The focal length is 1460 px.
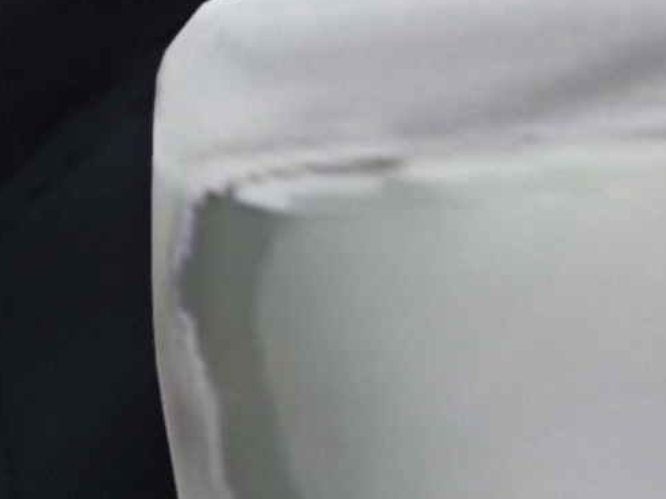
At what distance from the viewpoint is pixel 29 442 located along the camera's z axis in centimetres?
19.2

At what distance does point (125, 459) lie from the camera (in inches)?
8.46

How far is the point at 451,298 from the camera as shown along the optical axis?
0.163 meters

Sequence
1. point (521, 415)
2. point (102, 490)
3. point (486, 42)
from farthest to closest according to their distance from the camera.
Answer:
1. point (102, 490)
2. point (521, 415)
3. point (486, 42)

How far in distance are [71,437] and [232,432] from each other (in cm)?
4.5

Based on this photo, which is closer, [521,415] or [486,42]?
[486,42]

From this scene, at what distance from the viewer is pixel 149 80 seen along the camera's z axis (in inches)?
7.76

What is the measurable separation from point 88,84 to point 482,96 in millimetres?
58

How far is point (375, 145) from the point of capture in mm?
151

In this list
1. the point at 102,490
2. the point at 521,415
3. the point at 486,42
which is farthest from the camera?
the point at 102,490

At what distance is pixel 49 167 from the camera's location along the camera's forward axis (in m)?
0.182

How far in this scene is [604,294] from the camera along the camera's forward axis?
168mm

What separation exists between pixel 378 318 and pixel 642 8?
43 millimetres

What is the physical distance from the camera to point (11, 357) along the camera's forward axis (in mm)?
184

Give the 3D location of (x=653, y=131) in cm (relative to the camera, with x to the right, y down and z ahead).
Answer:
(3.4, -1.2, 15.7)

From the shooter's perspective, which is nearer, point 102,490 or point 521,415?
point 521,415

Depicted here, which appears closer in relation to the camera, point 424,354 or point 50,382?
point 424,354

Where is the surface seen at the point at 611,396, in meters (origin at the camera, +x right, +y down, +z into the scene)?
(0.033, 0.018, 0.177)

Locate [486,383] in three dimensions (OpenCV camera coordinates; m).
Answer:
(0.018, 0.016, 0.171)

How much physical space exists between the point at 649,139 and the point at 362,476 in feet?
0.163

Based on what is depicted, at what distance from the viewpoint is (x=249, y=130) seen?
14.9 cm
